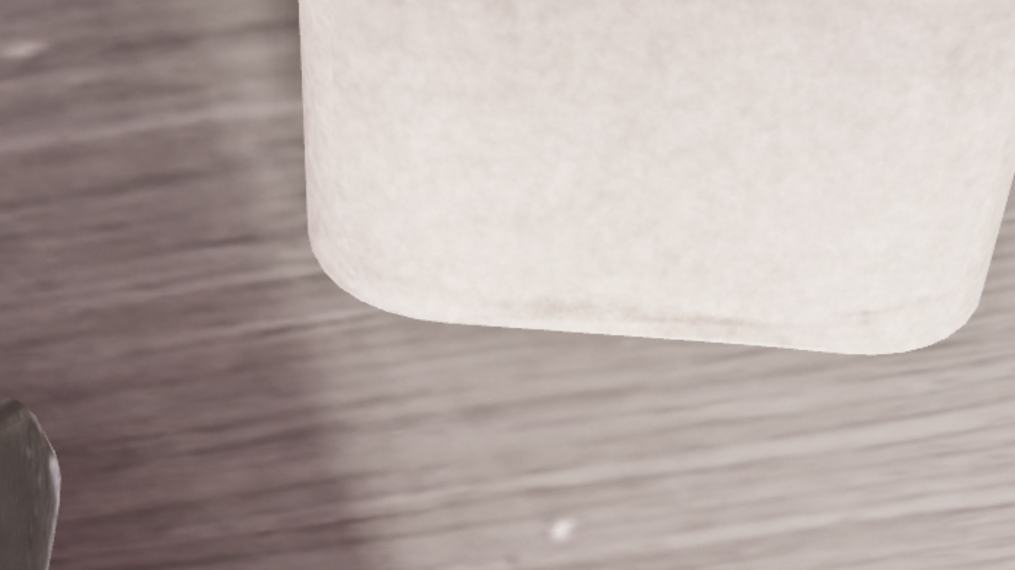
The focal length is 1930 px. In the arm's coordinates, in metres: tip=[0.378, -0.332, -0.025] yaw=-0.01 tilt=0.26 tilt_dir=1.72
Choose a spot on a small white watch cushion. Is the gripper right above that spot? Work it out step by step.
Small white watch cushion: at (859, 130)
Spot straight below the gripper: (616, 86)
Gap right in the picture ≈ 0.022 m
Gap up in the picture ≈ -0.005 m
Picture right, in the arm's axes = (cos(yaw), sin(yaw)) = (cos(-0.01), sin(-0.01)) = (1.000, -0.010)
Picture up, in the arm's axes = (-sin(yaw), cos(yaw)) = (0.010, 1.000)
Move = gap right * picture right + gap up * picture up = 0.022 * (1.000, -0.010) + (-0.005) * (0.010, 1.000) = (0.022, -0.005) m
Goal = tip + move = (0.378, -0.332) + (0.022, -0.005) = (0.400, -0.337) m
Distance to move = sqrt(0.022^2 + (-0.005)^2) = 0.023 m
Lined up (within 0.02 m)? 0.023 >= 0.02, so no
